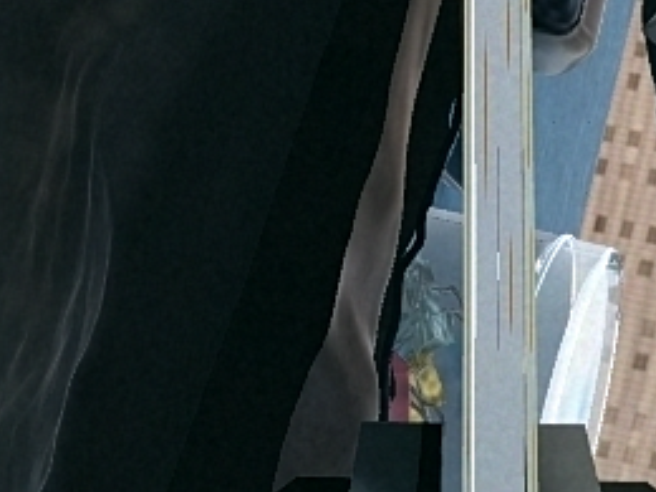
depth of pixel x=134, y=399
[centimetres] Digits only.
35.7

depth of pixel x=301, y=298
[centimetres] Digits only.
40.1

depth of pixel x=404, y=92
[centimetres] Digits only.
36.0

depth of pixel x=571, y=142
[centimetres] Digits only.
80.4

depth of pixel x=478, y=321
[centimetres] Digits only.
13.2

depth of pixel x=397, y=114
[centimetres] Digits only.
35.4

